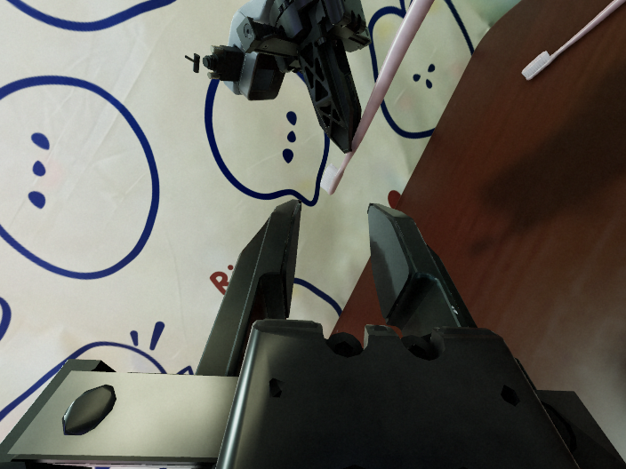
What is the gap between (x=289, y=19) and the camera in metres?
0.145

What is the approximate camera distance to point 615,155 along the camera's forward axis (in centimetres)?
17.2

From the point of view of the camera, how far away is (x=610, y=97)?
0.195 metres

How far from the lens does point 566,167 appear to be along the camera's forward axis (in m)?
0.201

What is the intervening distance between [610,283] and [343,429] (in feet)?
0.794

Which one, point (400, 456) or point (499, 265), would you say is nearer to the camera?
point (400, 456)

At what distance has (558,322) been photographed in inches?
6.18

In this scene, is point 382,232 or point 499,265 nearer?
point 382,232

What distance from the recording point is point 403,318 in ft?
0.229

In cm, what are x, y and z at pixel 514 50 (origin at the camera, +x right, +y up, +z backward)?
(33.0, 29.7, -34.8)

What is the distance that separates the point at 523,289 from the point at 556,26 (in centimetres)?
38.0

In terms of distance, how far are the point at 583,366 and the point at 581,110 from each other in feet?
0.809

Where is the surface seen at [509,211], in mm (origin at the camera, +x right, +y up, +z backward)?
(220, 24, -232)

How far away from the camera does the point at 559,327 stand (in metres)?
0.155

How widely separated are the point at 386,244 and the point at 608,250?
8.18 inches

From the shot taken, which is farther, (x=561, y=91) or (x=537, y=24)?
(x=537, y=24)

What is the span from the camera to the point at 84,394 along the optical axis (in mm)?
30
